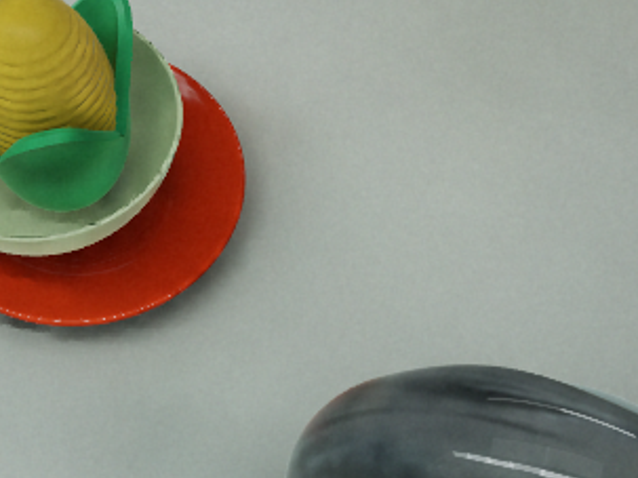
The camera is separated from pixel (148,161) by 473 mm.
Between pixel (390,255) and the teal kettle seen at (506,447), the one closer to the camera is the teal kettle seen at (506,447).
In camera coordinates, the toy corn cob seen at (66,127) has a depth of 436 mm.
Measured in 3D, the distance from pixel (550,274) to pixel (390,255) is 46 mm.
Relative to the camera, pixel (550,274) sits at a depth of 484 mm.
